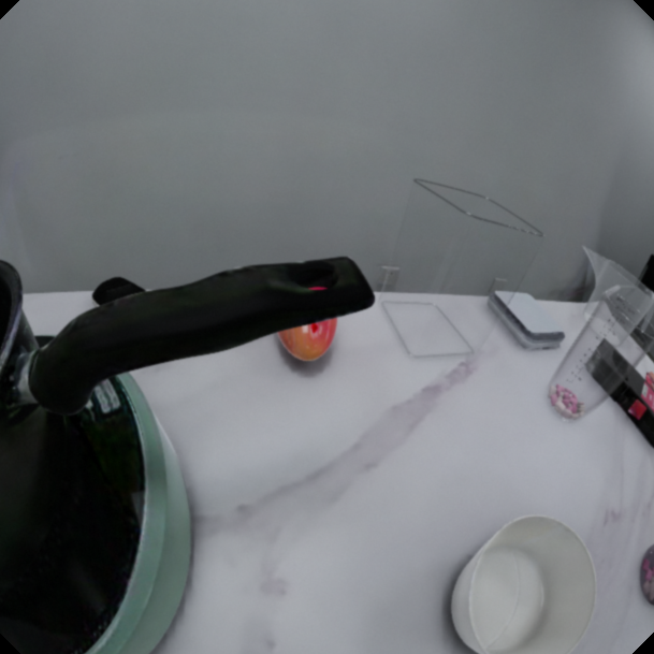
- Which sits further from the lens, the spot at pixel [395, 536] or the clear holder near [454, 271]? Reply in plain English.
- The clear holder near [454, 271], it's more distant.
- How far from the camera would you say the spot at pixel [292, 48] is? Reply in plain English.
- Depth: 25.9 inches.
- camera distance: the clear measuring cup near [615, 355] less than the spot at pixel [194, 605]?
- No
- Is the spot at pixel [560, 126] or is the small white bowl near [547, 597] the farther one from the camera? Reply in plain English.
- I think the spot at pixel [560, 126].
- the spot at pixel [479, 594] vs the spot at pixel [176, 295], which is further away
Reply in plain English.
- The spot at pixel [479, 594] is further away.
- Find the depth of the spot at pixel [633, 436]. Reply in plain English.
- I'd say 11.0 inches.
